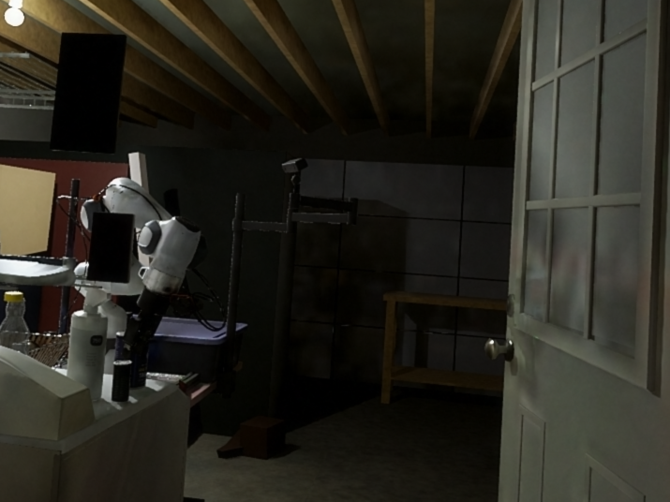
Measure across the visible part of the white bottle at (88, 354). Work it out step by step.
True span ~ 8.2 cm
Edge pixels: (68, 353), (104, 356)
Span in the image = sqrt((104 - 68)**2 + (356 - 353)**2) = 36 px
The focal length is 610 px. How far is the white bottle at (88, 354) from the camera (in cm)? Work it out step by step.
Depth = focal length * true span / span in the image = 610 * 8.2 / 36 = 138.9 cm
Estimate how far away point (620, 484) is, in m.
1.057
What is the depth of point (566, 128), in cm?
137.7
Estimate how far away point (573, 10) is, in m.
1.383
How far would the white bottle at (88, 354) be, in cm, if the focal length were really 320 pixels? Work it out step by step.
Depth = focal length * true span / span in the image = 320 * 8.2 / 36 = 72.9 cm
